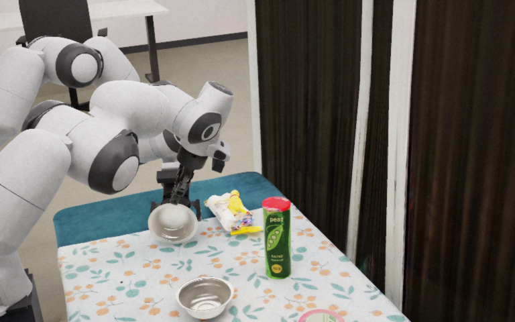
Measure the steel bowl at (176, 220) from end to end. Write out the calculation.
Physical span ≈ 13.3 cm
Edge pixels: (148, 223), (197, 223)
Span in the image = 197 − 148 = 49 px
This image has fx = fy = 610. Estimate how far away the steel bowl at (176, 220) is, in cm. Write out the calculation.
Distance from the camera = focal length × physical span ÷ span in the image = 610 × 13.3 ÷ 49 = 165.6 cm
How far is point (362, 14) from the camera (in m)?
1.874
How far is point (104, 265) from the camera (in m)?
1.586
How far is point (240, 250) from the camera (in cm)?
162.8
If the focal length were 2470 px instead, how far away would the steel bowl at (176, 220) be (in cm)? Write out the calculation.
Distance from the camera = focal length × physical span ÷ span in the image = 2470 × 13.3 ÷ 49 = 670.4 cm
